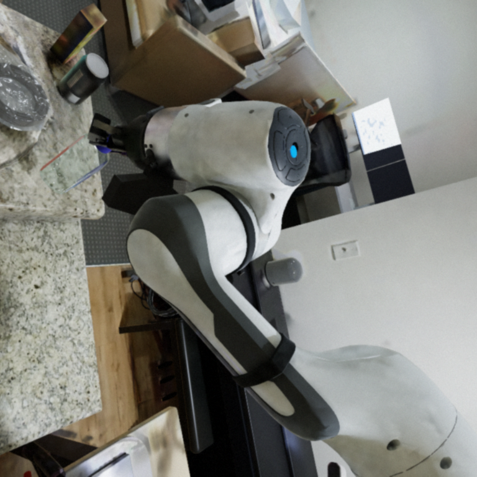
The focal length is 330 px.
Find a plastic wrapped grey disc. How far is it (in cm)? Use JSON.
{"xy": [13, 84], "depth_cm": 66.8}
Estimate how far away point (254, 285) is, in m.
1.60
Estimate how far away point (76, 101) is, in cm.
79.4
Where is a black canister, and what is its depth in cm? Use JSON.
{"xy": [81, 75], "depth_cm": 73.0}
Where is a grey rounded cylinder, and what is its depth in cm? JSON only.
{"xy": [277, 271], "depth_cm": 162.4}
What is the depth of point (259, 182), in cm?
30.3
